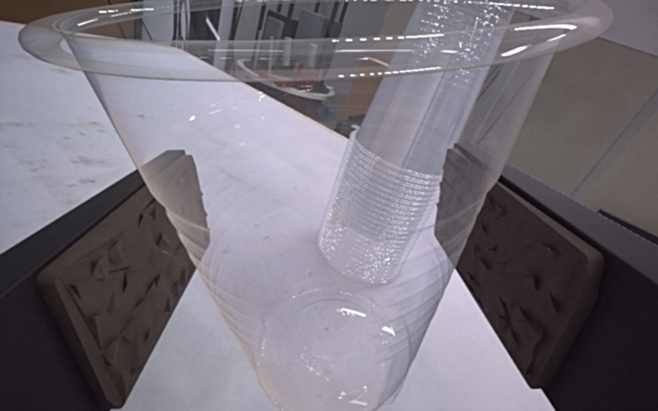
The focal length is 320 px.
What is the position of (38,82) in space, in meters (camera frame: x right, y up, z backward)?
(-0.295, 0.125, -0.324)

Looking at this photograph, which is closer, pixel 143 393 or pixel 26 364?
pixel 26 364

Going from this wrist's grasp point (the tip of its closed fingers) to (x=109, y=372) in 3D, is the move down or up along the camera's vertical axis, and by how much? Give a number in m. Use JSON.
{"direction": "down", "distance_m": 0.025}

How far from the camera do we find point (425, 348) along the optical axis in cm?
19.4

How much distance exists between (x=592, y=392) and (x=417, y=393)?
14.9 cm

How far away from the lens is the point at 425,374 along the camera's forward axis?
179 mm

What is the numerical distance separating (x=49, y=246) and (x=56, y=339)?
0.036 feet

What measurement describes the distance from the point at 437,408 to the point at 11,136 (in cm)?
33.8

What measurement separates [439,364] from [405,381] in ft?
0.098

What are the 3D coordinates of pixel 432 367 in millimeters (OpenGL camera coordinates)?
(60, -93, -184)

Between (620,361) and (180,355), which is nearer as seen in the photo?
(620,361)

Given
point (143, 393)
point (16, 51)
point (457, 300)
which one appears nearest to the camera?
point (143, 393)

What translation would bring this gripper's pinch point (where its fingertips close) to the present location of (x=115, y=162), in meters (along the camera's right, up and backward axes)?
(-0.166, 0.032, -0.170)

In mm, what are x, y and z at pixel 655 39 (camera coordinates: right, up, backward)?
(1242, 631, -1213)

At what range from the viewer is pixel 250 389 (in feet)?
0.464

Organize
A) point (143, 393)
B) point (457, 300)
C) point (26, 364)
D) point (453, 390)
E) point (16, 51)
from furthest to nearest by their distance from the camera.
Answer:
point (16, 51)
point (457, 300)
point (453, 390)
point (143, 393)
point (26, 364)

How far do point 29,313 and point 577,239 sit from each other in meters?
0.064

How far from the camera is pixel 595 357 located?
0.039m

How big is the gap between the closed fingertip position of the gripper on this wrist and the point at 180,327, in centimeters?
11.9

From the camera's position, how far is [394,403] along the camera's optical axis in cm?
15.8

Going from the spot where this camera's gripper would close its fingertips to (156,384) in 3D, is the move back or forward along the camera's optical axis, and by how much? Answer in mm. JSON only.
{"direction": "forward", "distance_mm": 50}

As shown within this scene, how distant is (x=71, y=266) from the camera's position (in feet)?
0.124

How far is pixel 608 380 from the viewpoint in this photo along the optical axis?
0.037 metres

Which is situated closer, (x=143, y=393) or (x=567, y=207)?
(x=567, y=207)

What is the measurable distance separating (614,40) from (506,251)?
69.40 inches

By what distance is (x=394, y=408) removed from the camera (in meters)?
0.156

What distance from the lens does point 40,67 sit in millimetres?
357
